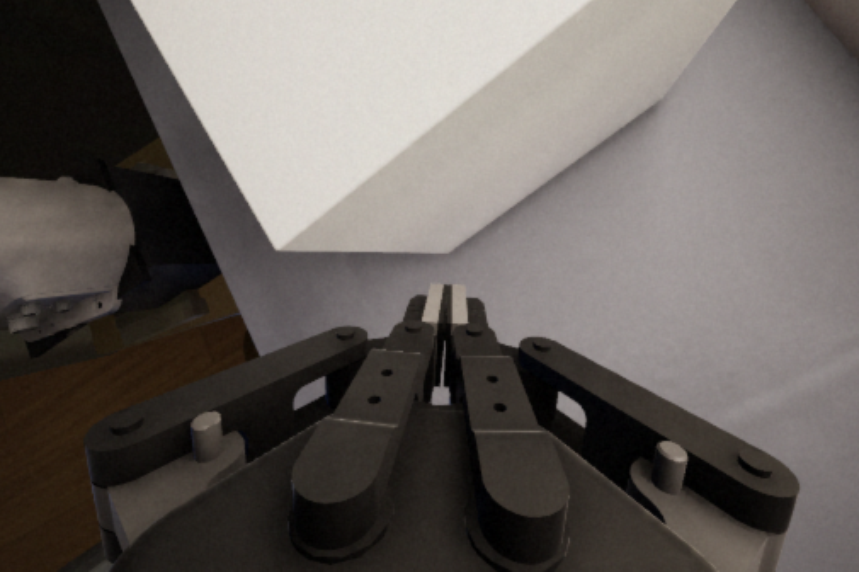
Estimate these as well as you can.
Lining my fingers up with the surface at column 708, row 211 takes a sideways move of 21 centimeters right.
The along-axis distance from the fingertips to the surface at column 170, row 26 works out to 2 centimeters.
The left-right offset of the surface at column 170, row 26 with respect to the end effector is 11 centimeters left.
The approach depth from the fingertips to the surface at column 708, row 211 is about 19 centimeters.
The TCP, moving up or down in the tool frame to center on the surface at column 170, row 26, needs to go 11 centimeters up.
Right now, the surface at column 849, row 242 is 34 centimeters from the gripper tips.
